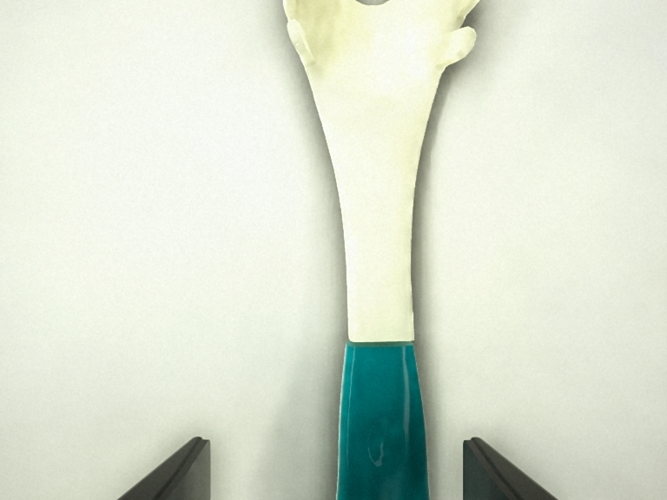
The camera sees the point at [419, 446] at a depth of 8.9 cm.
A straight line from the pasta spoon seen at [358, 98] to the point at [559, 205] would be 4.4 cm long.
The pasta spoon seen at [358, 98] appears at a camera distance of 9.2 cm.
The point at [576, 61] and the point at [315, 11] sit about 5.1 cm from each other.
The range from the camera to the point at [559, 205] is 9.9 cm.
The camera depth at the point at [576, 61] is 9.9 cm.
